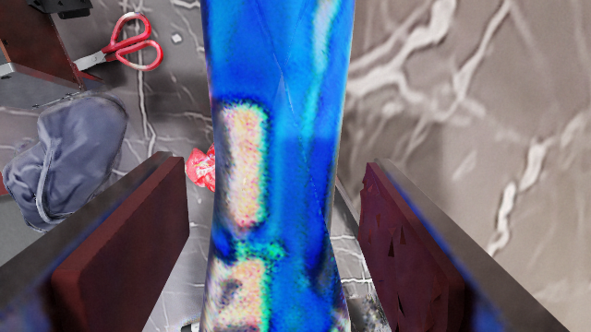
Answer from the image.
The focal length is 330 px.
How should I move, left or right, to get my gripper in line with the red handled scissors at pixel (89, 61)?
=> left
how far till the fingertips are even with the red handled scissors
Answer in inches. Roughly is fine.
=> roughly 14 inches
gripper cam: up or down to line up with the red handled scissors?
=> up
